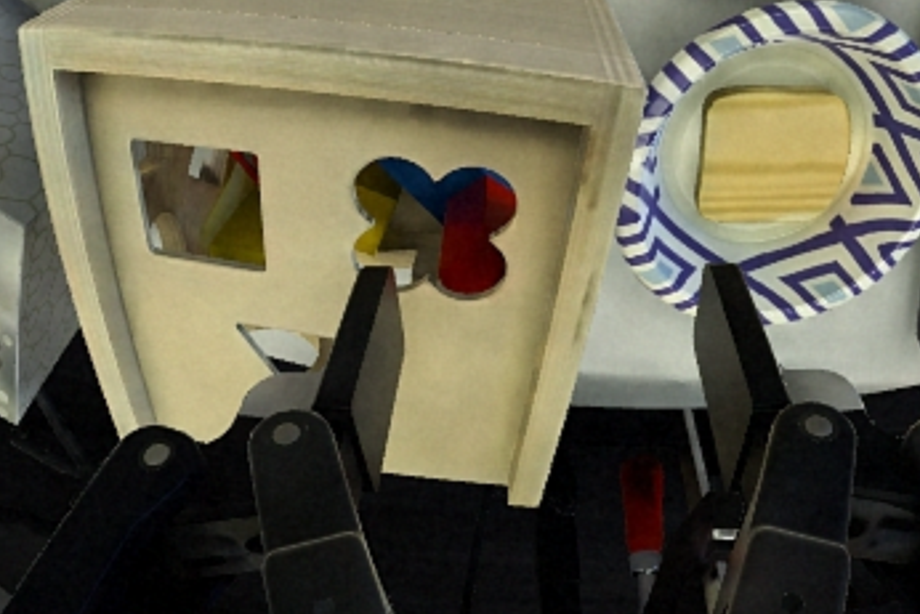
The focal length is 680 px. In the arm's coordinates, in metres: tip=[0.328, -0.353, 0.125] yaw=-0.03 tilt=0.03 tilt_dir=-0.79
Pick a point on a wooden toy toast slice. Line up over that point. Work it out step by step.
Wooden toy toast slice: at (761, 150)
Going straight down, the gripper lands at: (545, 213)
Gap right in the image ≈ 0.096 m
Gap up in the image ≈ -0.043 m (measured parallel to the ground, though from here the point appears above the landing spot)
Image right, in the arm's axes = (cos(yaw), sin(yaw)) = (cos(-0.03), sin(-0.03)) = (1.000, -0.030)
Image up, in the arm's axes = (-sin(yaw), cos(yaw)) = (0.030, 1.000)
Move = gap right · image right + gap up · image up = 0.096 · (1.000, -0.030) + (-0.043) · (0.030, 1.000) = (0.095, -0.046) m
New position = tip + move = (0.328, -0.353) + (0.095, -0.046) = (0.423, -0.399) m
Length of the move = √(0.095² + (-0.046)²) = 0.106 m
Lined up before moving (within 0.02 m)? 0.106 ≥ 0.02, so no
